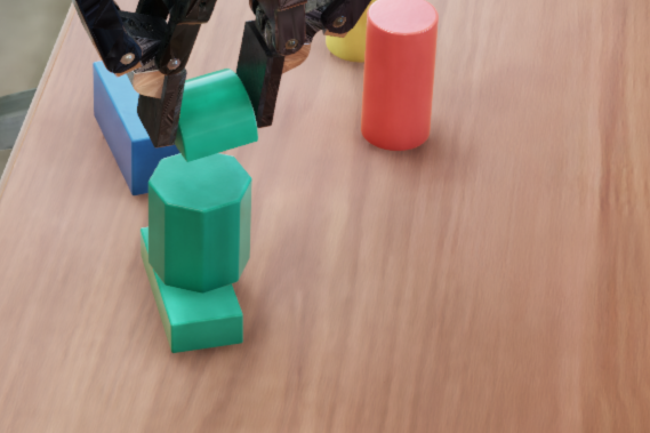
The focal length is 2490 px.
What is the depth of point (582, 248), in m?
1.01
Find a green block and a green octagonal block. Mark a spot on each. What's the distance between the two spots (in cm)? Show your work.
Green block: pixel (190, 321), depth ~ 94.4 cm
Green octagonal block: pixel (217, 231), depth ~ 94.2 cm
Offset in the image plane ~ 3.6 cm
Depth offset = 94.4 - 94.2 = 0.2 cm
Total distance = sqrt(offset in the image plane**2 + depth offset**2) = sqrt(3.6**2 + 0.2**2) = 3.6 cm
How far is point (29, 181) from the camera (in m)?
1.04
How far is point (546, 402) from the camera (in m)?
0.94
